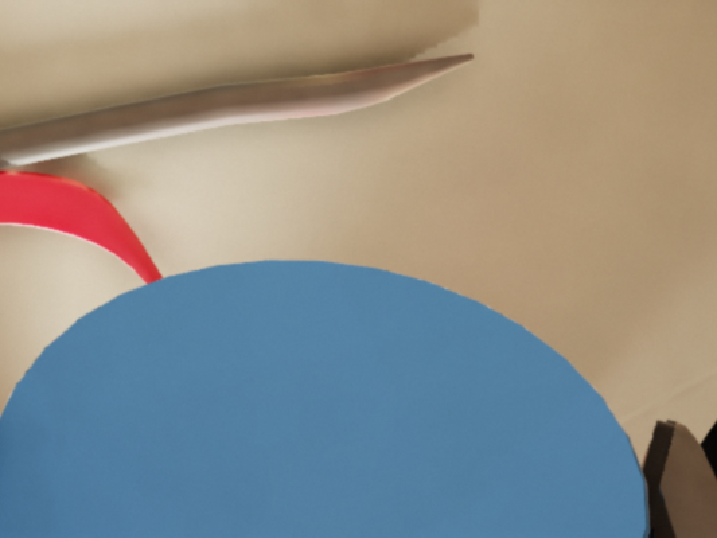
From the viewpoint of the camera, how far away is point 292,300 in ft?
0.40

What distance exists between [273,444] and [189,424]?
0.01 m

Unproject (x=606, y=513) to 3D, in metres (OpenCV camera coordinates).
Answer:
(0.029, 0.029, 0.100)

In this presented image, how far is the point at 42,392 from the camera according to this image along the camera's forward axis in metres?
0.11

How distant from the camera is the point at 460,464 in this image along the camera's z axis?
0.10 metres

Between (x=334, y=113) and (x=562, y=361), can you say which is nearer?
(x=562, y=361)

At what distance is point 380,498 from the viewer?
0.10 m

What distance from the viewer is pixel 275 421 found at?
10.9 cm

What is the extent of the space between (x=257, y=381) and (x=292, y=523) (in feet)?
0.07

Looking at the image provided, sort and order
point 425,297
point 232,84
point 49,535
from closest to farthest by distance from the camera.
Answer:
point 49,535 → point 425,297 → point 232,84

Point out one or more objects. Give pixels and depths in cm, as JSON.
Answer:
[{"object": "grey pen", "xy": [145, 120], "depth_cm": 16.8}, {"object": "red strip", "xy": [78, 201], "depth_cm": 18.0}]

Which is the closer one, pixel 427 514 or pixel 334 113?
pixel 427 514

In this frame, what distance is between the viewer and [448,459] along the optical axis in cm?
10.5

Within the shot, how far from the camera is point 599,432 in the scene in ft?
0.35

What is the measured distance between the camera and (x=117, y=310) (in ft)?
0.40

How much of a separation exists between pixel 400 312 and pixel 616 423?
0.03 metres

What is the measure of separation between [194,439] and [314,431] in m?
0.01

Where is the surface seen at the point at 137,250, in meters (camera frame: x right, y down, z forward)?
(-0.048, -0.004, 0.187)
